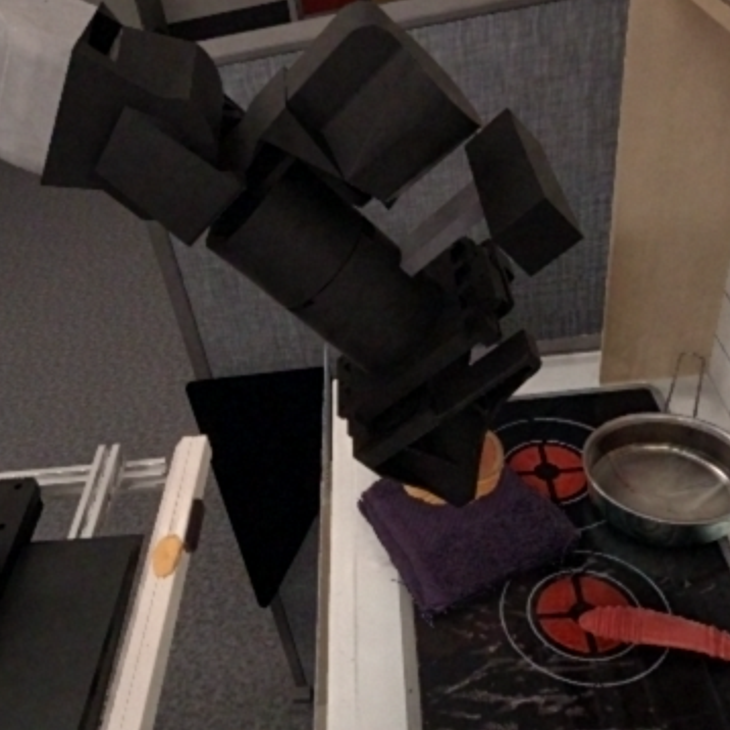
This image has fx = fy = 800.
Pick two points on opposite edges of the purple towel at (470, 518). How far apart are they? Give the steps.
Actual span ≈ 10.8 cm
Edge pixels: (391, 562), (534, 485)
Apparent span = √((534 − 391)² + (562 − 485)²) = 162 px
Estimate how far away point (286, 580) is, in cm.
99.5
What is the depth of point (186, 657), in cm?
125.2
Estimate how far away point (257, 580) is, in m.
0.99
